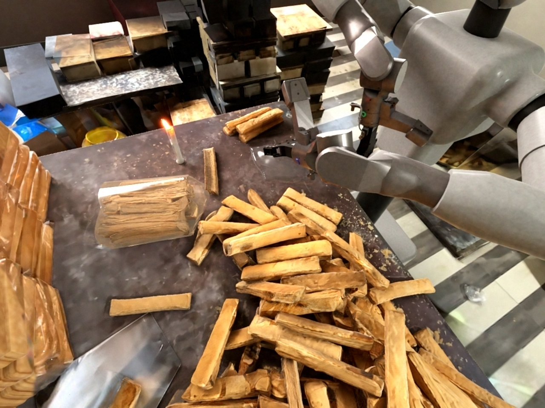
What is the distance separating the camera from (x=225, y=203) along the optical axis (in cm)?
76.5

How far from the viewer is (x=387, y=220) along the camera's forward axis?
145.1 centimetres

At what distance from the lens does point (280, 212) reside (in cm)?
74.8

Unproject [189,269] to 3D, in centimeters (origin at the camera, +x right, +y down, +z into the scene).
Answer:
(-21.2, 16.6, 67.2)

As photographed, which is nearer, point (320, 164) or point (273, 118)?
point (320, 164)

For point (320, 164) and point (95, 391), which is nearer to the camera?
point (320, 164)

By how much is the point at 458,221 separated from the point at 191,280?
56.8 centimetres

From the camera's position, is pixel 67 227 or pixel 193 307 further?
pixel 67 227

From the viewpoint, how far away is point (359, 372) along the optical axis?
0.453 m

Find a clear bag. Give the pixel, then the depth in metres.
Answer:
(148, 209), 0.670 metres

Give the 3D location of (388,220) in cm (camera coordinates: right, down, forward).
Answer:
(63.6, 9.0, 145.3)

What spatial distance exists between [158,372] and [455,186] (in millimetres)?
639

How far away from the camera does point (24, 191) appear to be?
0.657 meters

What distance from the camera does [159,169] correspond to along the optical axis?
847mm

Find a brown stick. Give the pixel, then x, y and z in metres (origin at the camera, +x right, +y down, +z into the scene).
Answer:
(327,280), at (0.118, 0.163, 0.563)

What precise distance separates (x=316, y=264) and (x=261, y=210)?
0.221 meters

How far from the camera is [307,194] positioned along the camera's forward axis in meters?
0.820

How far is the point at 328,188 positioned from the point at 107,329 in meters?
0.684

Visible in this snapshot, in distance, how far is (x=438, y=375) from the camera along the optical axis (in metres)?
0.522
